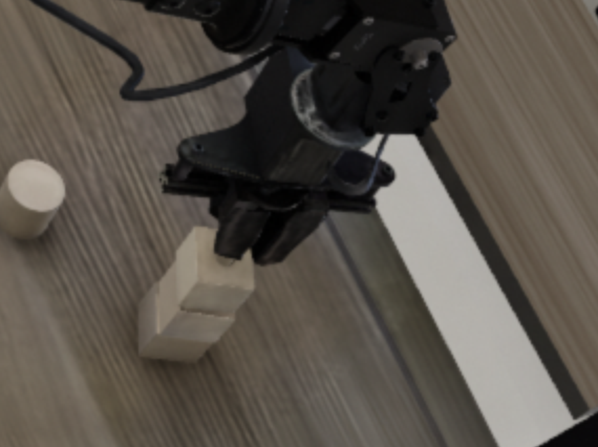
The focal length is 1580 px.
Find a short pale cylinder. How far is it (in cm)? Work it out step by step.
Position in the image: (15, 210)
Opposite edges: (6, 234), (48, 165)
Size in the image = √((48 - 6)² + (234 - 165)²) = 81 px
Real size ≈ 4.0 cm
Depth = focal length × real size / size in the image = 1580 × 4.0 / 81 = 78.0 cm
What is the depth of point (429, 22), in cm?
59.3
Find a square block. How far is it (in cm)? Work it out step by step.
Position in the image: (196, 292)
Opposite edges: (176, 269), (253, 269)
Size in the image = 253 - 176 = 77 px
Real size ≈ 3.8 cm
Depth = focal length × real size / size in the image = 1580 × 3.8 / 77 = 78.0 cm
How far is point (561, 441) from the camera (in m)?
0.869
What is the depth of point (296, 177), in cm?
68.2
